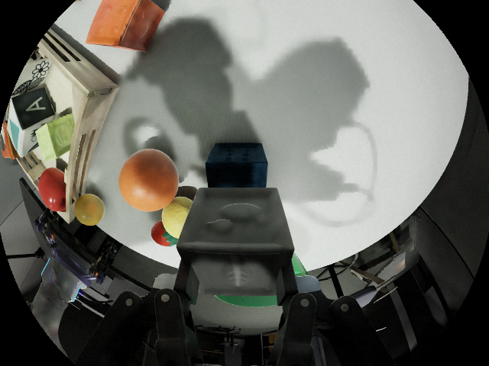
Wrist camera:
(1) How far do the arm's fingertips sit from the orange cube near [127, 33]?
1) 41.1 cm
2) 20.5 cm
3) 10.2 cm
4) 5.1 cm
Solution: 2)
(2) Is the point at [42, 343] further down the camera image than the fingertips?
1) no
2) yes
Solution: 2)
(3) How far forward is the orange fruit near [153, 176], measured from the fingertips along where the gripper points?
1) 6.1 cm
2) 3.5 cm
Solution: 1)
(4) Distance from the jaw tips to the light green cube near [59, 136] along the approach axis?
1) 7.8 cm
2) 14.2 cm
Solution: 1)
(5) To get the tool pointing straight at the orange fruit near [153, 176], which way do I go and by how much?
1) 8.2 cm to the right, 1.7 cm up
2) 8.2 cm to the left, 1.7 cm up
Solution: 2)
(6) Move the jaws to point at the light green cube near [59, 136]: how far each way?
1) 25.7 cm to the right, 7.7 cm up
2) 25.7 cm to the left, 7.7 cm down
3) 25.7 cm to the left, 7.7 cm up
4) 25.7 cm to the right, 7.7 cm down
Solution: 3)
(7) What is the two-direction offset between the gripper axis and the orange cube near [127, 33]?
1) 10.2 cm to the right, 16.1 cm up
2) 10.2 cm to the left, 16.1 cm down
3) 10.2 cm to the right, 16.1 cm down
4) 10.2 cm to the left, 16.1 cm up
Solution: 4)
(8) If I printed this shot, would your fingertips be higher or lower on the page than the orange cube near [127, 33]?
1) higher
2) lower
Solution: 2)
